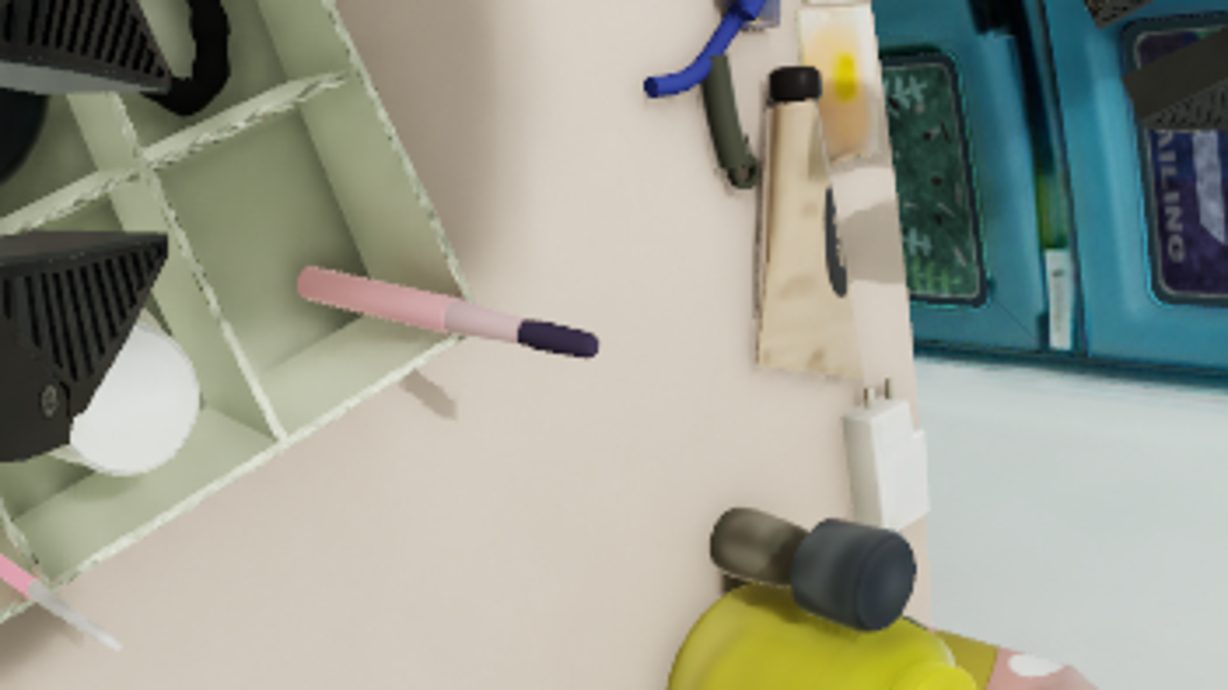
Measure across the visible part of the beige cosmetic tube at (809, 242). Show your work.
Actual span ≈ 13.8 cm
Opposite edges: (809, 66), (809, 371)
Span in pixels = 371 - 66 = 305 px
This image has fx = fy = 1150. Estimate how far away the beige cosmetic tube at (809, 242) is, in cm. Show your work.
Depth = focal length × actual span / span in pixels = 1150 × 13.8 / 305 = 52.0 cm
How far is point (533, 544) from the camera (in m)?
0.425
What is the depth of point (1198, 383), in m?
0.845
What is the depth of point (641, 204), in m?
0.458
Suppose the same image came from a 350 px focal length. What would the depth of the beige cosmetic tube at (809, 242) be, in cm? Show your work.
Depth = focal length × actual span / span in pixels = 350 × 13.8 / 305 = 15.8 cm
